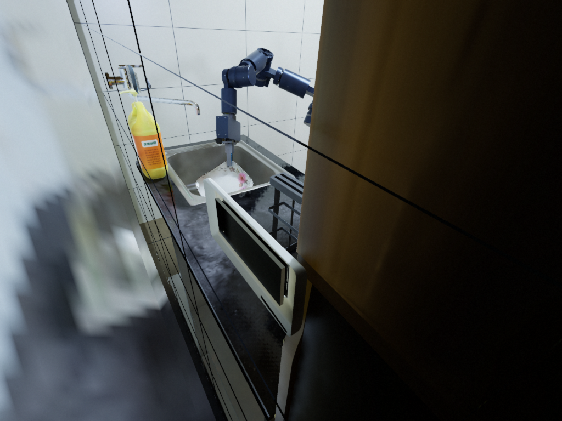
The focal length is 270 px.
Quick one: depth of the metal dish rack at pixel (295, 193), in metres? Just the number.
0.414

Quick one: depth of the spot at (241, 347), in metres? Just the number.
0.433

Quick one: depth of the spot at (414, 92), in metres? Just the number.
0.085

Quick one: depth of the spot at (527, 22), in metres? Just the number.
0.060

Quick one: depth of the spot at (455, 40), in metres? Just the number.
0.072

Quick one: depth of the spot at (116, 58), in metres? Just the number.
1.392

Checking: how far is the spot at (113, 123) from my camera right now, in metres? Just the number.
1.527

